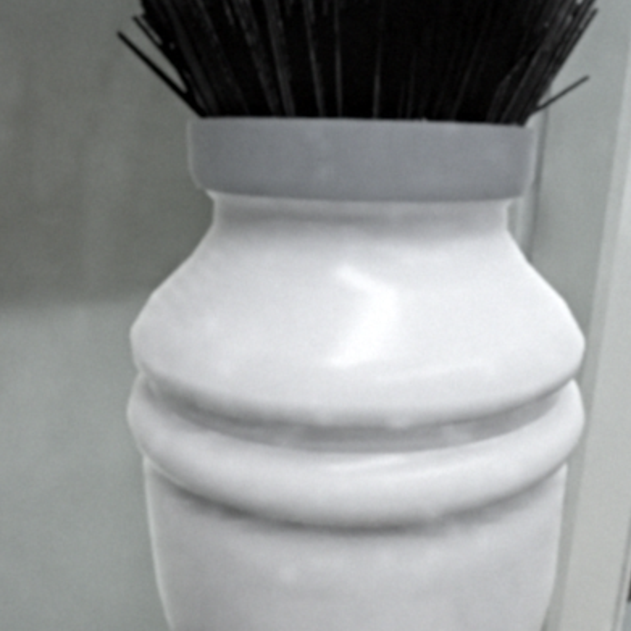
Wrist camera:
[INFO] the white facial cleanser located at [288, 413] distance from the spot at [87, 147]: 5.7in
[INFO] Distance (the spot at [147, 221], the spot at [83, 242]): 0.7in
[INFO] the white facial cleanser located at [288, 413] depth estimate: 1.5in
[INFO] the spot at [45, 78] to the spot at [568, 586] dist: 6.5in
